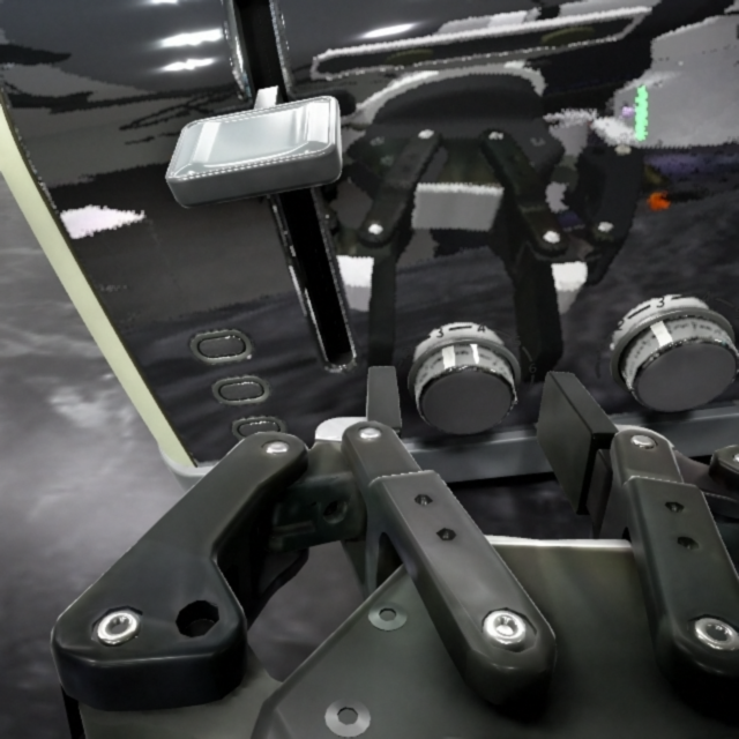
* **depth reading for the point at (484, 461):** 20 cm
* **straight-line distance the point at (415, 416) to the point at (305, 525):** 7 cm
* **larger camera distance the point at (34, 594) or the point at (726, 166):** The point at (34, 594)
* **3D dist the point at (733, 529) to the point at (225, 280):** 13 cm
